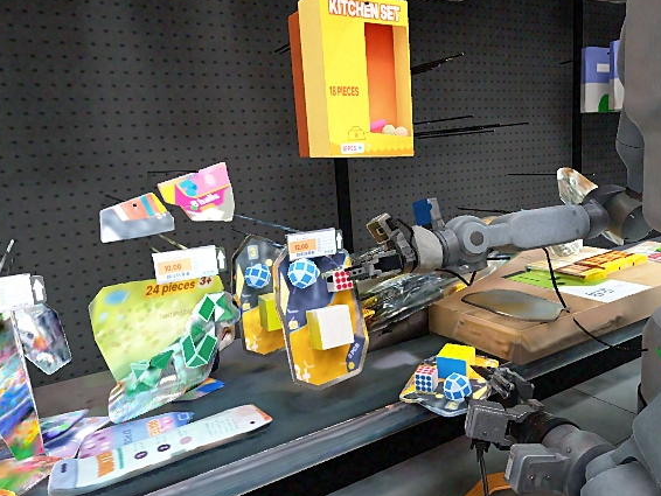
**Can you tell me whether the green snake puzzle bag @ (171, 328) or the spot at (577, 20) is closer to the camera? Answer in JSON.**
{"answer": "green snake puzzle bag @ (171, 328)"}

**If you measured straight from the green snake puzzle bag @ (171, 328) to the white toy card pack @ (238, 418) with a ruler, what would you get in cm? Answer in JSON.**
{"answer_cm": 18.2}

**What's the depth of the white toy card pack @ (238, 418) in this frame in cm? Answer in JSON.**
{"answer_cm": 79.0}

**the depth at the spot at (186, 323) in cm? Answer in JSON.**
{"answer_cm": 85.6}

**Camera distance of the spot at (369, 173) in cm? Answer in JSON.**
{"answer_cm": 132.5}

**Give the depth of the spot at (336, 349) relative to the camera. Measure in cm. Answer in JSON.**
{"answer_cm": 82.8}

